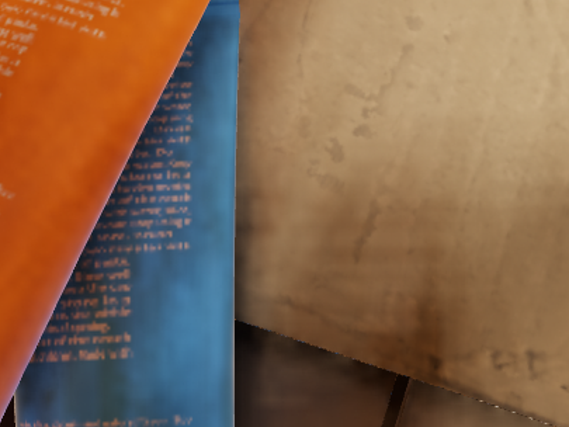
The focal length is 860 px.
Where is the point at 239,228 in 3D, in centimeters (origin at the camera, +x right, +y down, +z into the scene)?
(-0.7, 0.2, 14.2)

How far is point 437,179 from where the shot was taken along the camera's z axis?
0.146 metres

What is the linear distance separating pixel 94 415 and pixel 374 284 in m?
0.049

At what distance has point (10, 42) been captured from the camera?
118 millimetres

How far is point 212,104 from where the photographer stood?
0.141 meters

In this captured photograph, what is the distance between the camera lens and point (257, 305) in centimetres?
14.1

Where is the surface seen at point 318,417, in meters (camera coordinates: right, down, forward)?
(0.006, 0.035, 0.150)

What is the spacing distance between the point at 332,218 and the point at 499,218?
2.7cm

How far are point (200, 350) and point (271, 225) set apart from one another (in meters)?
0.025

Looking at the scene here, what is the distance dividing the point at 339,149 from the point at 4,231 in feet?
0.195

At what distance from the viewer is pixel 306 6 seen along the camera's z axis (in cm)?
14.8

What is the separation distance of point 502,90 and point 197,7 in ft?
0.181

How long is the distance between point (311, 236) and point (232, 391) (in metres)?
0.028

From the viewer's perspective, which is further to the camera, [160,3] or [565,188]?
[565,188]

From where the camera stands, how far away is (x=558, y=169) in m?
0.148

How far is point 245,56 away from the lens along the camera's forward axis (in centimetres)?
14.6

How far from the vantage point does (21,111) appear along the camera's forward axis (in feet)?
0.374

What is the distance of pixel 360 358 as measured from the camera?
141 mm

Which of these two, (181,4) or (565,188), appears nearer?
(181,4)

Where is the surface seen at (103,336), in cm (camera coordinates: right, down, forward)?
(-2.7, 1.8, 12.8)
